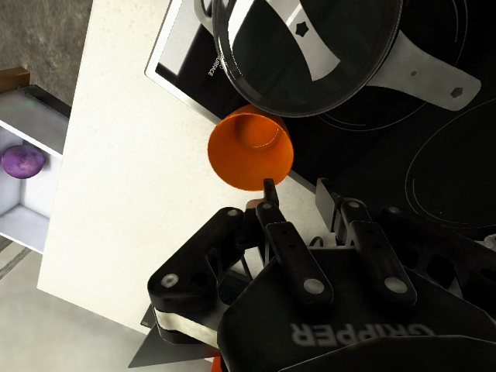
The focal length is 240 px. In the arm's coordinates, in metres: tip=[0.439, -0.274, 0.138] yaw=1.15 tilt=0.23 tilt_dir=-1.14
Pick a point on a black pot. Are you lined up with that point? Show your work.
Black pot: pixel (422, 77)
Where the gripper would land: (293, 127)
Gap right in the image ~ 0.082 m
Gap up in the image ~ 0.067 m
Image right, in the arm's axes = (cos(yaw), sin(yaw)) = (cos(1.15), sin(1.15)) = (0.408, 0.913)
Image up, in the arm's axes = (-sin(yaw), cos(yaw)) = (-0.913, 0.408)
Move = gap right * image right + gap up * image up = 0.082 * (0.408, 0.913) + 0.067 * (-0.913, 0.408) = (-0.028, 0.102) m
Target = tip + move = (0.439, -0.274) + (-0.028, 0.102) = (0.411, -0.172) m
Length of the move = sqrt((-0.028)**2 + 0.102**2) = 0.106 m
Lined up (within 0.02 m)? 0.106 >= 0.02, so no
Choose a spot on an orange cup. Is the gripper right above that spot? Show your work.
Orange cup: pixel (241, 150)
Where the gripper would land: (293, 127)
Gap right in the image ~ -0.056 m
Gap up in the image ~ -0.022 m
Image right, in the arm's axes = (cos(yaw), sin(yaw)) = (cos(1.15), sin(1.15)) = (0.408, 0.913)
Image up, in the arm's axes = (-sin(yaw), cos(yaw)) = (-0.913, 0.408)
Move = gap right * image right + gap up * image up = -0.056 * (0.408, 0.913) + (-0.022) * (-0.913, 0.408) = (-0.003, -0.060) m
Target = tip + move = (0.439, -0.274) + (-0.003, -0.060) = (0.436, -0.334) m
Length of the move = sqrt((-0.003)**2 + (-0.060)**2) = 0.060 m
Lined up (within 0.02 m)? 0.060 >= 0.02, so no
